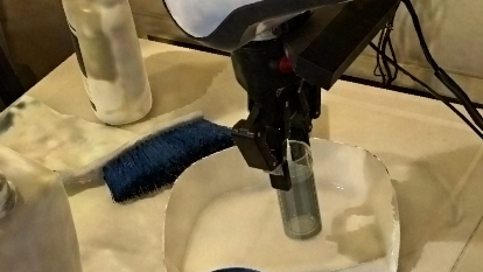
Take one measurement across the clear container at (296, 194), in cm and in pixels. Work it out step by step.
Real size: about 11.0 cm
Endpoints: (289, 140), (303, 241)
Size in pixels = sqrt((303 - 289)^2 + (241 - 140)^2) = 102 px
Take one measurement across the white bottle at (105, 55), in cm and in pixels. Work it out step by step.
Real size: about 7.8 cm
Endpoints: (78, 63), (139, 46)
Size in pixels = sqrt((139 - 78)^2 + (63 - 46)^2) = 63 px
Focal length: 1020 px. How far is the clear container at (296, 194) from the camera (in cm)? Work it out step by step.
Distance from the camera = focal length * real size / size in pixels = 1020 * 11.0 / 102 = 110.0 cm
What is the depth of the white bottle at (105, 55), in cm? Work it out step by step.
Distance from the camera = focal length * real size / size in pixels = 1020 * 7.8 / 63 = 126.3 cm
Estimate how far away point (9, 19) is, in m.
1.67
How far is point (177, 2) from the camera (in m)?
0.76
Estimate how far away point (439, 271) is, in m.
1.04
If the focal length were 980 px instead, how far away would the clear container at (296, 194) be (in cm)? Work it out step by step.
Distance from the camera = focal length * real size / size in pixels = 980 * 11.0 / 102 = 105.7 cm
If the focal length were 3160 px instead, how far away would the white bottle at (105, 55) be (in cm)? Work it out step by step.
Distance from the camera = focal length * real size / size in pixels = 3160 * 7.8 / 63 = 391.2 cm
